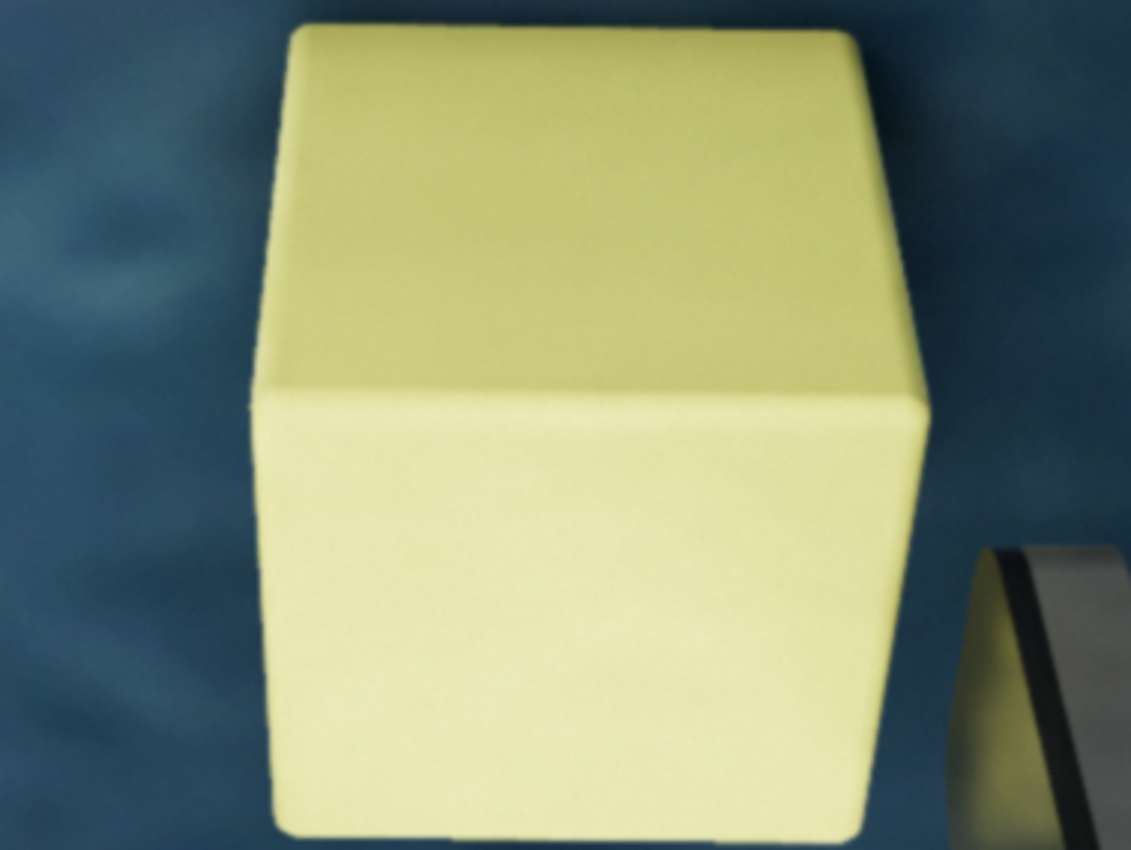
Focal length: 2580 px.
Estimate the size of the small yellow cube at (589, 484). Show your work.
True size ≈ 4.6 cm
Endpoints: (585, 840), (595, 27)
Size in the image = √((595 - 585)² + (840 - 27)²) = 813 px
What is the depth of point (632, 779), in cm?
14.3
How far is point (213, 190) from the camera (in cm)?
15.9
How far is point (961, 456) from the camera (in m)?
0.173
